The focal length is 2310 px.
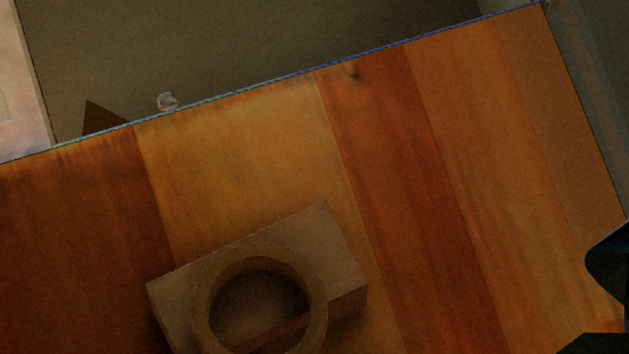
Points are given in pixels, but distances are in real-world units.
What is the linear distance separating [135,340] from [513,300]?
117mm

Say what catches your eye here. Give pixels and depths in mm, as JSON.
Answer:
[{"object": "wooden ring", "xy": [266, 260], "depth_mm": 676}]

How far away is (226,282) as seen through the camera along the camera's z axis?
2.251ft

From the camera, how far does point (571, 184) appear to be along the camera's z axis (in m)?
0.726

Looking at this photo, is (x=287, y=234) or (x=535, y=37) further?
(x=535, y=37)

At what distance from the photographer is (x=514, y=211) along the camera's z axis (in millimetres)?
724

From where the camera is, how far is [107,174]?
28.63 inches

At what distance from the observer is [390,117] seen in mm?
733

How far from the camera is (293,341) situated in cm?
71.1

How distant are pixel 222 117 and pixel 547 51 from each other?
10.6 centimetres

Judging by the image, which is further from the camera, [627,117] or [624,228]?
[627,117]

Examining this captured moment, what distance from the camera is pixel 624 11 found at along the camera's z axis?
1.319m

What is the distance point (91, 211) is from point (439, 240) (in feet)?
0.359

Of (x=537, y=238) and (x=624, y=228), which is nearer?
(x=624, y=228)

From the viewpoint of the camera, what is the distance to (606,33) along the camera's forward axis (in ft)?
4.315

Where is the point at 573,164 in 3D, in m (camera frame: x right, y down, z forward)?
(0.082, -0.004, 0.728)

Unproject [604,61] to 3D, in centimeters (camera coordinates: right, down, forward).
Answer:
(16.5, -6.5, 131.0)
